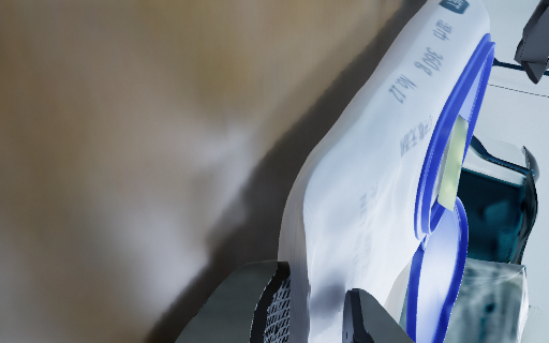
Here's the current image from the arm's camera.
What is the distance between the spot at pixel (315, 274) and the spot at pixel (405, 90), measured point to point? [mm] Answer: The distance is about 61 millimetres.
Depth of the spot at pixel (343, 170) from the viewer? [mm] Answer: 100 millimetres.
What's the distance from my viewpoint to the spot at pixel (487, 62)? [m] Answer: That's 0.215 metres.
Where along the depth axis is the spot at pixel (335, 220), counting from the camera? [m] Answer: Maybe 0.100 metres.
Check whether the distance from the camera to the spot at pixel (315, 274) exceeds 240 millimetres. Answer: No.
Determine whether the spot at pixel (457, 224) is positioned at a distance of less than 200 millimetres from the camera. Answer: No.
